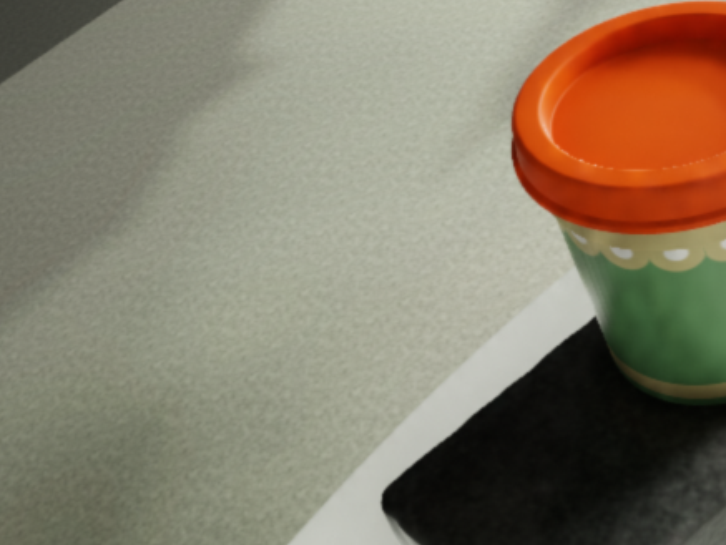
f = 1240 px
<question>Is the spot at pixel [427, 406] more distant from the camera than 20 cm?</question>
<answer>Yes.</answer>
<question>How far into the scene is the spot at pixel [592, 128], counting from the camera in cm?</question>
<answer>19.7</answer>
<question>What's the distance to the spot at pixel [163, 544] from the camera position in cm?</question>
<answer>174.8</answer>
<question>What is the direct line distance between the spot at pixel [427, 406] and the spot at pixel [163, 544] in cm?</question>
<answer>153.7</answer>
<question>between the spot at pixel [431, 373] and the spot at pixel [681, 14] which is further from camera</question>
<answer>spot at pixel [431, 373]</answer>
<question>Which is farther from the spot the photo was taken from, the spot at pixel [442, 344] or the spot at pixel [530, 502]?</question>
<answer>spot at pixel [442, 344]</answer>
